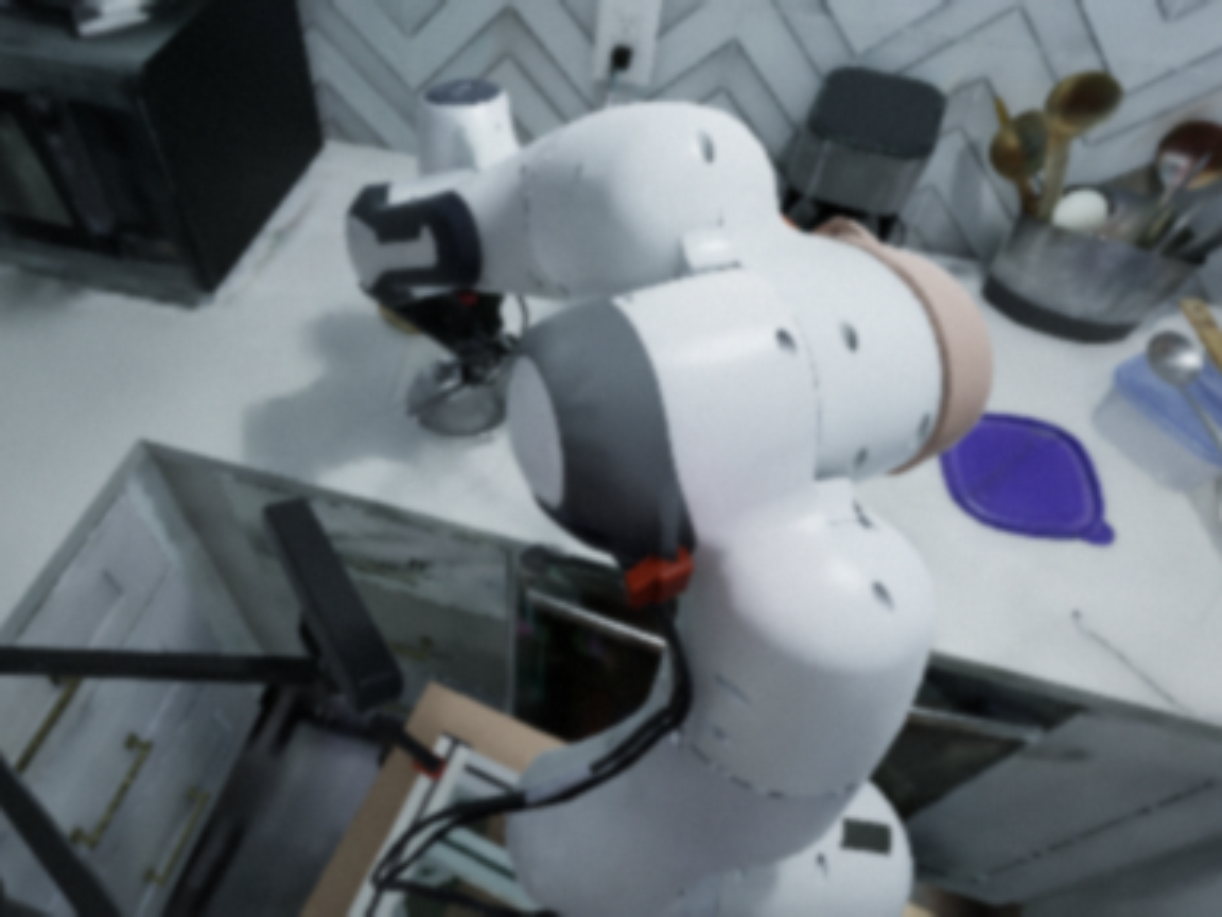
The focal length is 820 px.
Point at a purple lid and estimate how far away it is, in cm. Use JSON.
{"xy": [1013, 463], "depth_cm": 94.9}
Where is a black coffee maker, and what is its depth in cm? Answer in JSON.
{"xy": [851, 132], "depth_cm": 90.9}
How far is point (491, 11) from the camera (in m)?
1.095
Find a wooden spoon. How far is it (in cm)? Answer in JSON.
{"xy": [1083, 100], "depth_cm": 85.8}
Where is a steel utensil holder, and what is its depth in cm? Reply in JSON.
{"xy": [1096, 310], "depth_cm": 101.8}
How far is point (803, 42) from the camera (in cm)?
101.2
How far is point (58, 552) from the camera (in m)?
0.879
